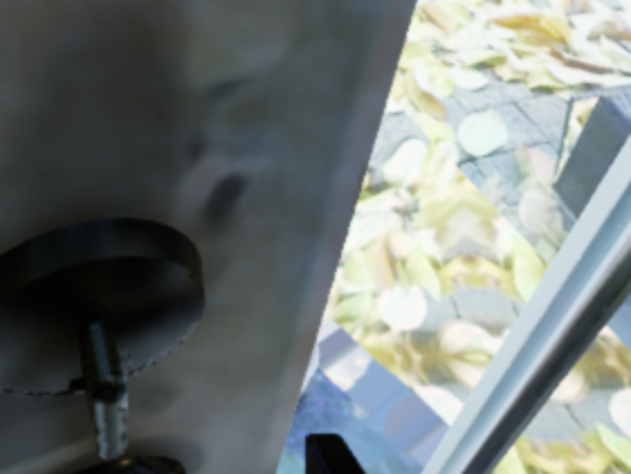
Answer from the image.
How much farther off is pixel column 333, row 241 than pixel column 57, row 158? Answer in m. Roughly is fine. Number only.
0.07
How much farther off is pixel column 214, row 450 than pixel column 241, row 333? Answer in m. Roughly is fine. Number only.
0.07
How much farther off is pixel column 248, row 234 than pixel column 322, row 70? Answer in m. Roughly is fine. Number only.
0.04
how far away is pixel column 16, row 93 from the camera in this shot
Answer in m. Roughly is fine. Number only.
0.14
